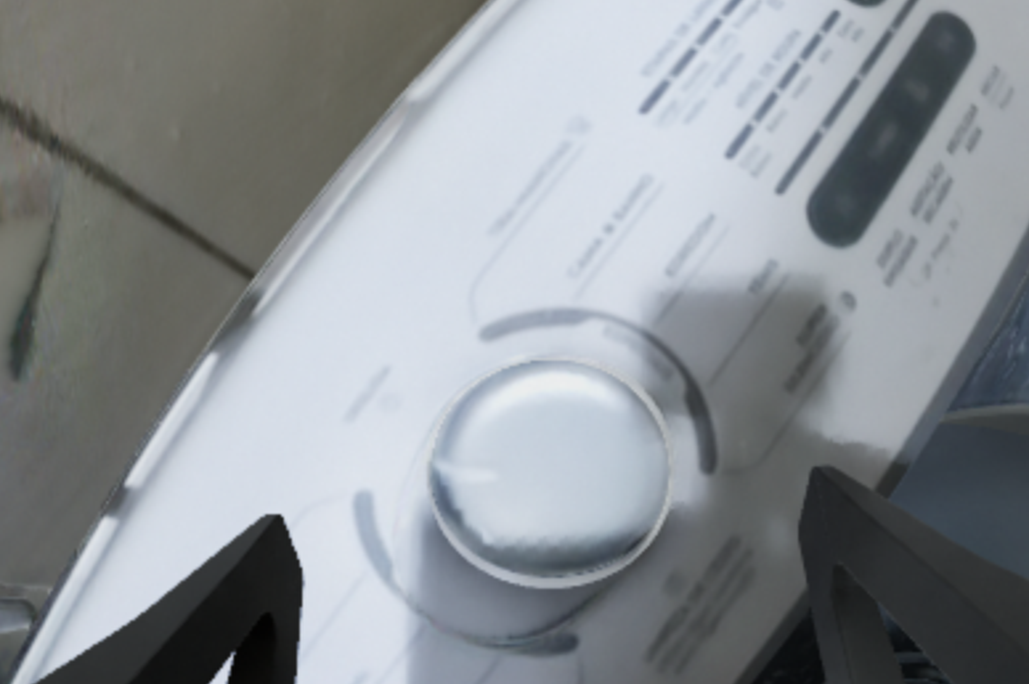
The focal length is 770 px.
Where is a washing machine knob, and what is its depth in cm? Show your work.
Position in the image: (539, 502)
Edges: (427, 473), (676, 473)
Span in the image = 676 - 427 = 249 px
Physical span ~ 5.6 cm
Depth = focal length * physical span / span in the image = 770 * 5.6 / 249 = 17.3 cm
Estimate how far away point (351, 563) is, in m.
0.193
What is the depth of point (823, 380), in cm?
19.4
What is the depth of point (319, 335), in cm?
19.5
